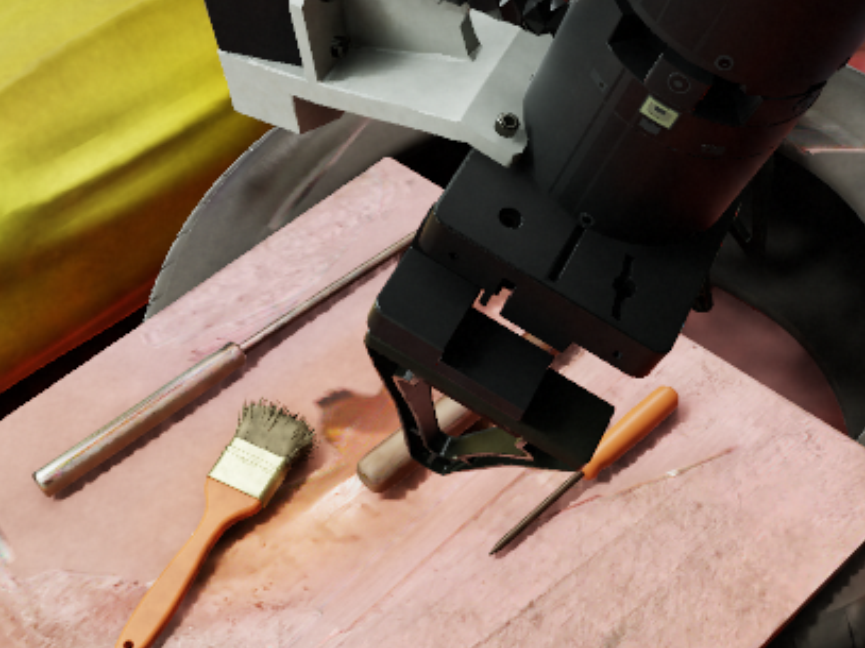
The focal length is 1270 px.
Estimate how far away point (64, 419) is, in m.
0.80
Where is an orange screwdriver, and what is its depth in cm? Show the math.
Position in the image: (653, 406)
Endpoints: (489, 556), (675, 389)
Size in the image = sqrt((675 - 489)^2 + (556 - 389)^2) = 250 px
Physical size ≈ 14.7 cm
Distance = focal length * physical size / size in the image = 1270 * 14.7 / 250 = 74.7 cm
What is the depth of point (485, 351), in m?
0.30
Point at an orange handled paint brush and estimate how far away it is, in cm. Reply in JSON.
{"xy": [232, 496], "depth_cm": 72.5}
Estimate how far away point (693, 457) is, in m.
0.72
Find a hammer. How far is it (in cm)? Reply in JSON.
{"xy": [379, 470], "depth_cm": 71.9}
